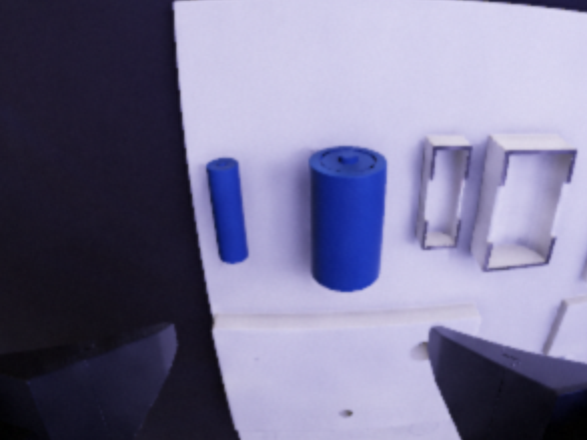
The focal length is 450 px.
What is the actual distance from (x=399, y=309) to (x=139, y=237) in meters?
0.149

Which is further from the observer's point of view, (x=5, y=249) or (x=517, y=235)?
(x=5, y=249)

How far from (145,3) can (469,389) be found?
189 mm

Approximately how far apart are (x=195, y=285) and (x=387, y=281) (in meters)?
0.106

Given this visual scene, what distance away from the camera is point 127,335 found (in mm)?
125

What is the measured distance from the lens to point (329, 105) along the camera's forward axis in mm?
187

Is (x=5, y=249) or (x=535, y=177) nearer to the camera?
(x=535, y=177)

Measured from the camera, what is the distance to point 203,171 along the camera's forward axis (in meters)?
0.205

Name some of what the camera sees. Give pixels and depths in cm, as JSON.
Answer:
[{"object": "thin blue cylinder", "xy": [227, 195], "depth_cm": 19.4}, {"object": "large blue cylinder", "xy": [341, 239], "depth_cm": 18.3}]

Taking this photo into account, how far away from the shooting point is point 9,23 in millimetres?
173

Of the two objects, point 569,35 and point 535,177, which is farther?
point 535,177

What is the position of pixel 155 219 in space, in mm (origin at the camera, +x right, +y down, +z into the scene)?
(-72, 1, 226)

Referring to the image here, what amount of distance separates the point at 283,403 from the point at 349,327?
7.9 centimetres

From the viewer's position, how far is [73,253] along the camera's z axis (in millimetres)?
240

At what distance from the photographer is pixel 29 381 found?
76mm

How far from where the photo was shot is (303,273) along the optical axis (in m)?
0.234

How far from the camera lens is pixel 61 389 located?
86mm

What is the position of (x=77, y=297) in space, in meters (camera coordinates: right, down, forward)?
(-0.136, 0.052, 0.258)
